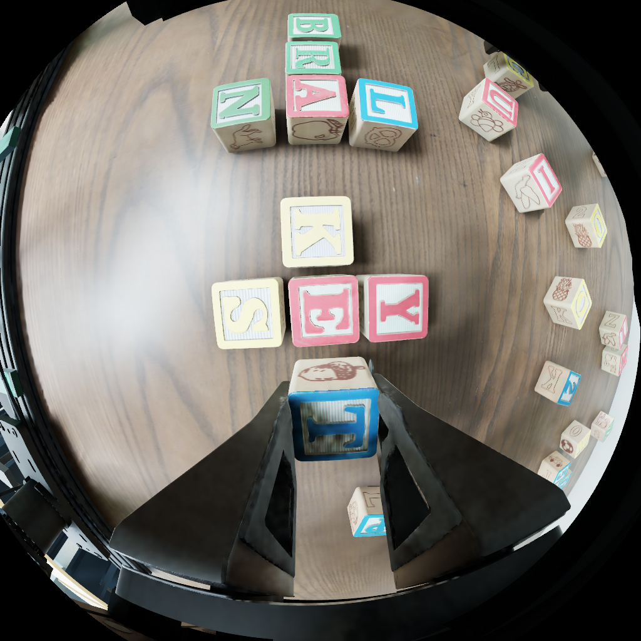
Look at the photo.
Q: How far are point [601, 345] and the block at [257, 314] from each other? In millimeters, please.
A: about 371 millimeters
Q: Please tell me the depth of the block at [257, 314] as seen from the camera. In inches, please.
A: about 4.3 inches
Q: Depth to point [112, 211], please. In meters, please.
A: about 0.118 meters
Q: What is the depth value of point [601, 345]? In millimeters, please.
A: about 174 millimeters
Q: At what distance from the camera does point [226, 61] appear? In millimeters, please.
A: about 103 millimeters
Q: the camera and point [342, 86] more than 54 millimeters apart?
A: yes
